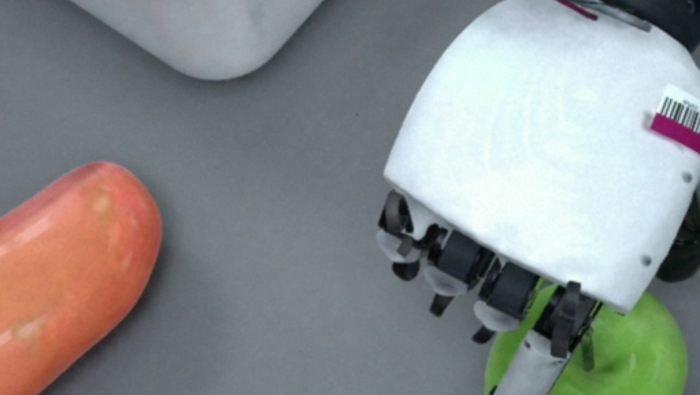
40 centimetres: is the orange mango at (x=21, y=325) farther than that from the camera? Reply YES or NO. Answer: YES.
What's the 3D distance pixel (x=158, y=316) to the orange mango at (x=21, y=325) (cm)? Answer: About 7.4 centimetres.
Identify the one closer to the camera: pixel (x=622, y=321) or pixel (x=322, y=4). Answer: Pixel (x=622, y=321).
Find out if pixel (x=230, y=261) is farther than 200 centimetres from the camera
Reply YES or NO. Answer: NO.
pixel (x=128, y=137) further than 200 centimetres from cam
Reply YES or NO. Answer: NO.
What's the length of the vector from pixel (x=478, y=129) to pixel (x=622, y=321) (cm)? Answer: About 13.1 centimetres.
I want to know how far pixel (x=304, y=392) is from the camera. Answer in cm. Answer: About 74.1 centimetres.
